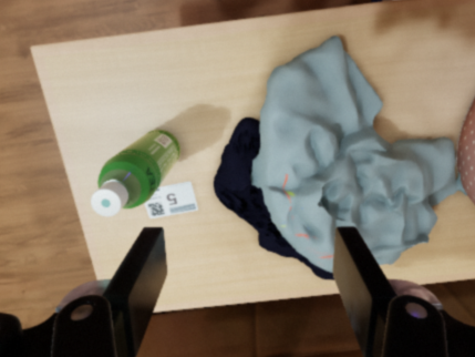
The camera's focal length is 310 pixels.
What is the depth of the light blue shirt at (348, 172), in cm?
46.3
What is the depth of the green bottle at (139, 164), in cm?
36.6
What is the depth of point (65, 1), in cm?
86.2
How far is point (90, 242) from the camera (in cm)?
55.3
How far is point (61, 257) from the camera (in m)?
1.069
